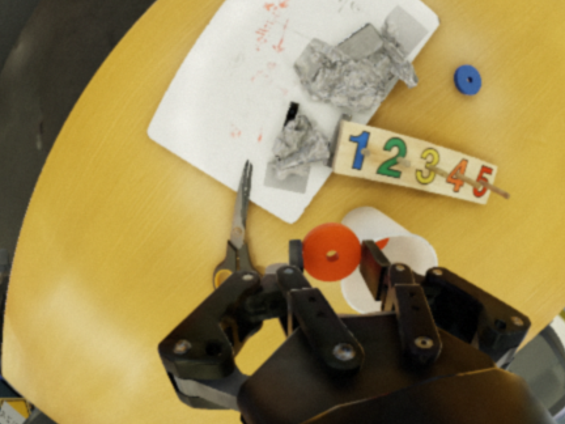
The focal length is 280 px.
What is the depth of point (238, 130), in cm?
27.1
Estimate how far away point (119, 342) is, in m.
0.385
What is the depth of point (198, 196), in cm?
30.2
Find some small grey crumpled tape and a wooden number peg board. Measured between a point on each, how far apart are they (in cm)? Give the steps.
Small grey crumpled tape: at (300, 156), depth ≈ 27.1 cm
Wooden number peg board: at (447, 166), depth ≈ 28.6 cm
Gap across the image ≈ 16.7 cm
Depth gap = 28.6 − 27.1 = 1.5 cm
Distance = √(gap across the image² + depth gap²) = √(16.7² + 1.5²) = 16.8 cm
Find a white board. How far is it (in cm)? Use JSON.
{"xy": [247, 93], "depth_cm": 25.8}
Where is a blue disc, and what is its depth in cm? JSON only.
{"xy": [467, 81], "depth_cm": 25.9}
